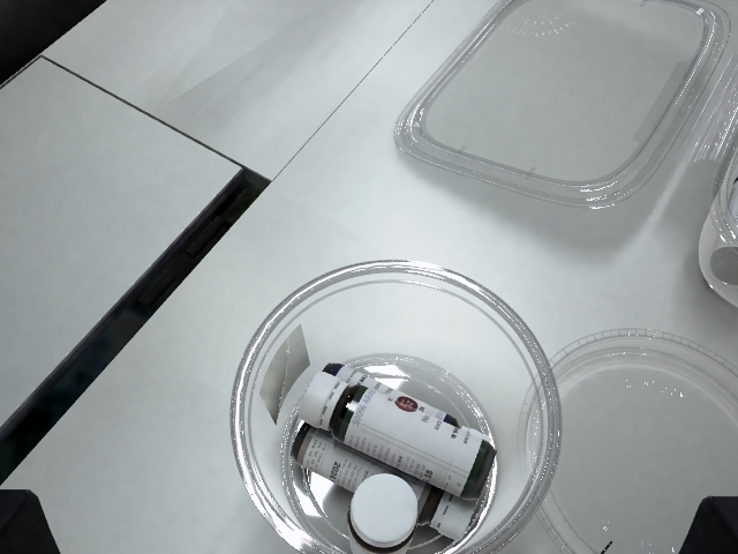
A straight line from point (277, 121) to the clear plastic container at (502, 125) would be 12.8 cm long.
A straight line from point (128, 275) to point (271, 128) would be 11.7 cm long.
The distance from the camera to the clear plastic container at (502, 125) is 37.7 cm.
